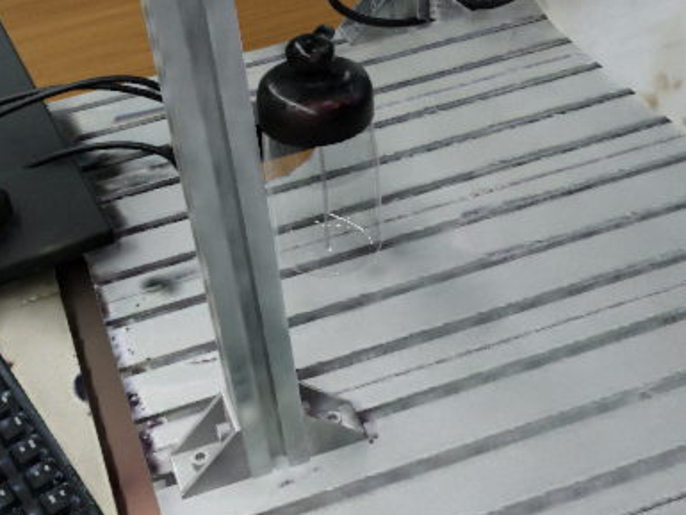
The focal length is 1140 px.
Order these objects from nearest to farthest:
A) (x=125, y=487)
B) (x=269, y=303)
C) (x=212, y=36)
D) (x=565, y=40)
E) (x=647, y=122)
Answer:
(x=212, y=36) < (x=269, y=303) < (x=125, y=487) < (x=647, y=122) < (x=565, y=40)

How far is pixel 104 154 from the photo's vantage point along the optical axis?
2.530ft

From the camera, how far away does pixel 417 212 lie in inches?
27.50

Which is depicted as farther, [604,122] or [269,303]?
[604,122]

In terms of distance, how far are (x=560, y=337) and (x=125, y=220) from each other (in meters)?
0.279

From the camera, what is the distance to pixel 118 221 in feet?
2.333

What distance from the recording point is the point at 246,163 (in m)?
0.438

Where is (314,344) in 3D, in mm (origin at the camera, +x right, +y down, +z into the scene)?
(-16, 47, 615)

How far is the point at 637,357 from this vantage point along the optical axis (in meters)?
0.594

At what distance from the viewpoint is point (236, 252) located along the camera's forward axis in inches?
18.66

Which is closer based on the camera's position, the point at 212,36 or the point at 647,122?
the point at 212,36

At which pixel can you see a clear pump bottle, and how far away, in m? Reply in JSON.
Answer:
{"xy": [341, 236], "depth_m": 0.629}

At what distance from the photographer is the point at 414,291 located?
64.3cm

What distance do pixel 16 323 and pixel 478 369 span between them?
272 mm

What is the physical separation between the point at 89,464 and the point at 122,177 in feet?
0.766

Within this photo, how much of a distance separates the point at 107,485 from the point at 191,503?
0.054 metres

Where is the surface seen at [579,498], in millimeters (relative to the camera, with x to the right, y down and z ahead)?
(109, 111, 544)

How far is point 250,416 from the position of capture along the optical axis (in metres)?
0.522
